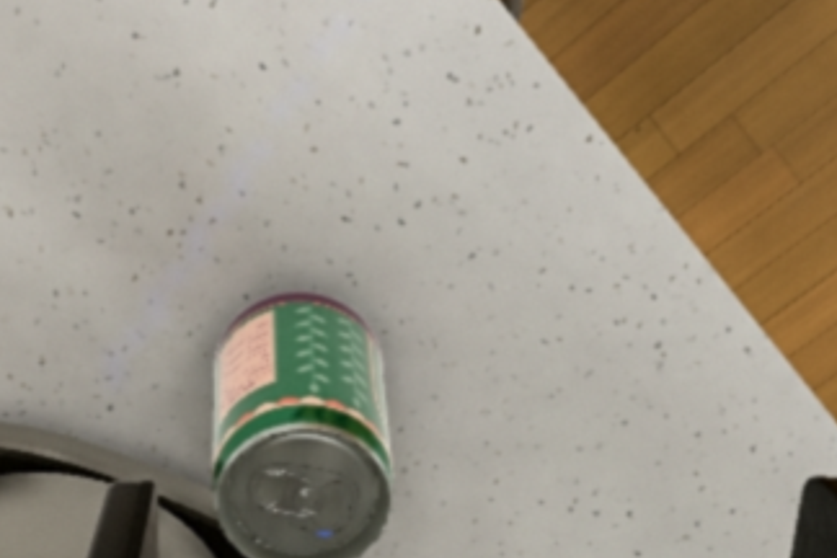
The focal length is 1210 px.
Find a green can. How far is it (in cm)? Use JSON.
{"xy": [321, 357], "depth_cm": 36.6}
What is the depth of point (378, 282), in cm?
41.3
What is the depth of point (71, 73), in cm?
37.7
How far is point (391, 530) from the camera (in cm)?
46.0
